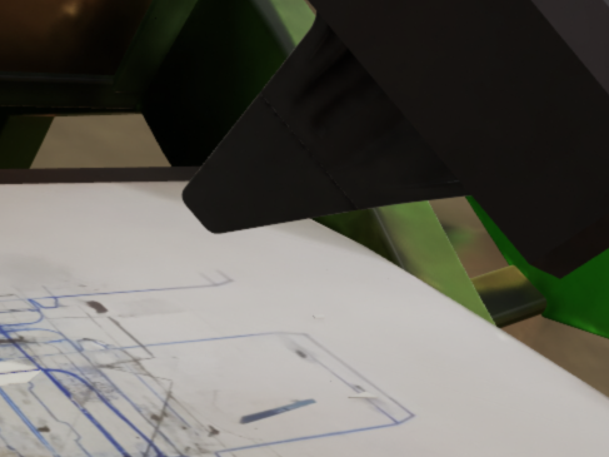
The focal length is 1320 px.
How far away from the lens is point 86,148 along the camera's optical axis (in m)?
2.184

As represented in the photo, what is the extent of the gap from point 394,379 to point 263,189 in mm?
411

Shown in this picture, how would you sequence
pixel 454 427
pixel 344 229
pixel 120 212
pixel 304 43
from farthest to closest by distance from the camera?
pixel 344 229
pixel 120 212
pixel 454 427
pixel 304 43

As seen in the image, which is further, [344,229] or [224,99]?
[224,99]

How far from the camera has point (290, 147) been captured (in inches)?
9.62

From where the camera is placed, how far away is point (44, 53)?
100.5 centimetres

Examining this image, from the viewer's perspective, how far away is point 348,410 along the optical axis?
61.2cm

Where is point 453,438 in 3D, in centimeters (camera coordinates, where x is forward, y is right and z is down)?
(60.5, 6.6, 9.4)

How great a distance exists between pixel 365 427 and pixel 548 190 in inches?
17.29

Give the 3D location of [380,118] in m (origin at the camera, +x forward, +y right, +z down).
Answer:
(0.236, 0.014, -0.020)

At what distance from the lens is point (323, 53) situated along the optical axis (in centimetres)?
23.0

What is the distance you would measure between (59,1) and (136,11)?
0.225 feet

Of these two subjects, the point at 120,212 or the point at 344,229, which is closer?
the point at 120,212

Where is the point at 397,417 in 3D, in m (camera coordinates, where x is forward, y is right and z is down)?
(0.614, 0.042, 0.086)

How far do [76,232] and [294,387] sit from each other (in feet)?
0.666

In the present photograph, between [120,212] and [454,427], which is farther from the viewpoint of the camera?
[120,212]

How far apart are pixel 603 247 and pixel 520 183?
1.5 centimetres

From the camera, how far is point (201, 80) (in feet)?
3.317

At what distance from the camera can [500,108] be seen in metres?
0.167

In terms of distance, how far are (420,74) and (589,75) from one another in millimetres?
21

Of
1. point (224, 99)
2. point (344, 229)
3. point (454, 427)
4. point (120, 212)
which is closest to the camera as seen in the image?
point (454, 427)

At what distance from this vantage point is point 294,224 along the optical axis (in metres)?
0.851

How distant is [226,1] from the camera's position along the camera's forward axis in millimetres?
986
